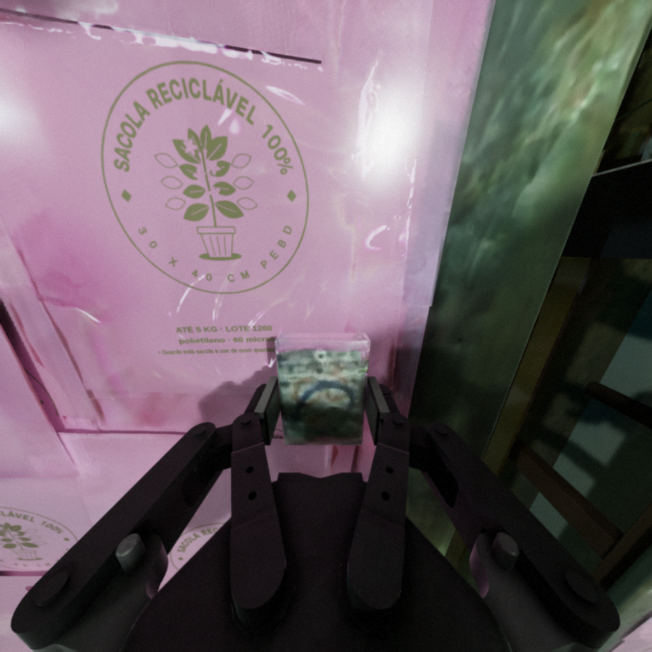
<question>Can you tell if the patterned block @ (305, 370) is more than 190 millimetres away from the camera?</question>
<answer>no</answer>
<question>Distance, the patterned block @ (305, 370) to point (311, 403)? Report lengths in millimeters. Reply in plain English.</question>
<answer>As the crow flies, the patterned block @ (305, 370) to point (311, 403) is 24 millimetres.</answer>
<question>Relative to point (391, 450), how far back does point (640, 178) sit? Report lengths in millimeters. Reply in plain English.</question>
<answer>With point (391, 450) set to zero depth, point (640, 178) sits at 239 millimetres.</answer>
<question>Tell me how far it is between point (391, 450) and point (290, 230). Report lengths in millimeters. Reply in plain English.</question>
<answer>The segment joining point (391, 450) and point (290, 230) has a length of 168 millimetres.</answer>
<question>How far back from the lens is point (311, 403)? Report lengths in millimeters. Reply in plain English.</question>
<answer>Point (311, 403) has a depth from the camera of 135 millimetres.</answer>
